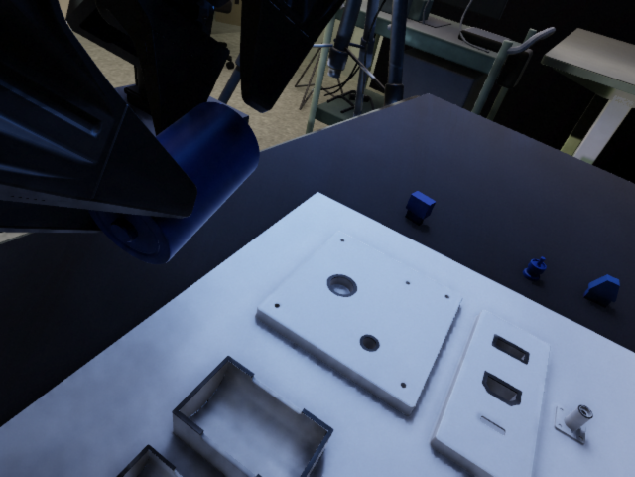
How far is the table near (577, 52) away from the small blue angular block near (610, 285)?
154.5 cm
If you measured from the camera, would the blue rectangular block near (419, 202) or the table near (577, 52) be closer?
the blue rectangular block
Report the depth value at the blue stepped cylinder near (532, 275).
36.1 cm
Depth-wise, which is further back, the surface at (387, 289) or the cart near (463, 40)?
the cart near (463, 40)
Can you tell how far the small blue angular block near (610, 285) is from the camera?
34.2 cm
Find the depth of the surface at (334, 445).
21.1 cm
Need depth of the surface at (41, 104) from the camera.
9.0 cm
